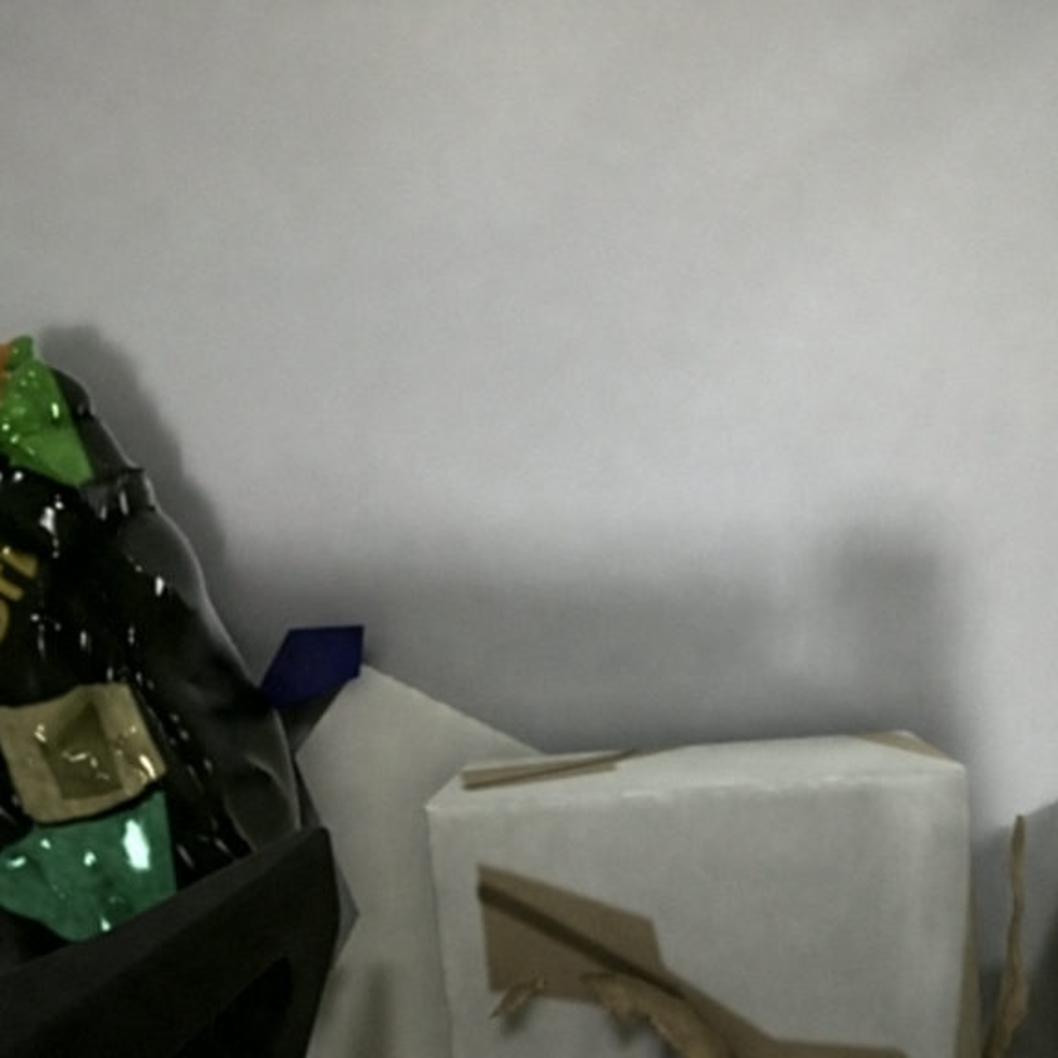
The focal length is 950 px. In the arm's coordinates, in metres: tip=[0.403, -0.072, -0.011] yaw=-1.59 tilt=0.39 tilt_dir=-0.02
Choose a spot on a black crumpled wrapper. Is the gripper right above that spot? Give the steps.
Black crumpled wrapper: pixel (11, 671)
Spot straight below the gripper: (709, 852)
Offset right in the picture: about -0.083 m
Offset up in the picture: about 0.022 m
Picture right, in the arm's axes = (cos(yaw), sin(yaw)) = (cos(-1.59), sin(-1.59)) = (-0.019, -1.000)
Picture up, in the arm's axes = (-sin(yaw), cos(yaw)) = (1.000, -0.019)
Move = offset right * picture right + offset up * picture up = -0.083 * (-0.019, -1.000) + 0.022 * (1.000, -0.019) = (0.024, 0.083) m
Goal = tip + move = (0.403, -0.072) + (0.024, 0.083) = (0.427, 0.011) m
Length of the move = sqrt(0.024^2 + 0.083^2) = 0.086 m
Lined up (within 0.02 m)? 0.086 >= 0.02, so no
